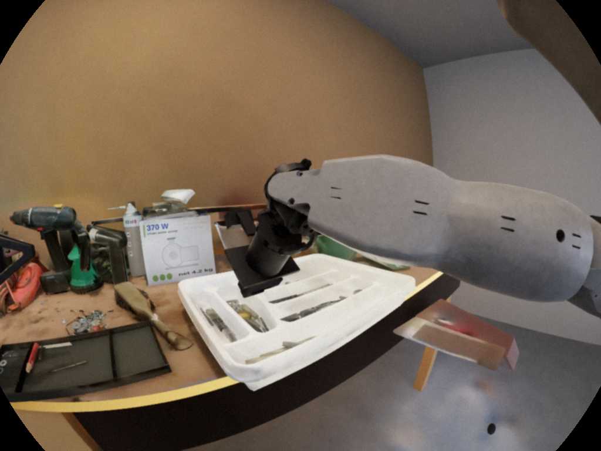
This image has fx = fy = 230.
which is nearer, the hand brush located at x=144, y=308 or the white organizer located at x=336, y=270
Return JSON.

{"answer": "hand brush"}

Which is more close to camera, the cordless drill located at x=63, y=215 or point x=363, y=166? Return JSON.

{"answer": "point x=363, y=166"}

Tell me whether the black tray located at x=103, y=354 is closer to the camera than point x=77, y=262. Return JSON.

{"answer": true}

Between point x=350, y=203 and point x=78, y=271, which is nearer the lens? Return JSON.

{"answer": "point x=350, y=203"}

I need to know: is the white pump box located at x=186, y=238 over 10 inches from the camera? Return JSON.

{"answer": true}

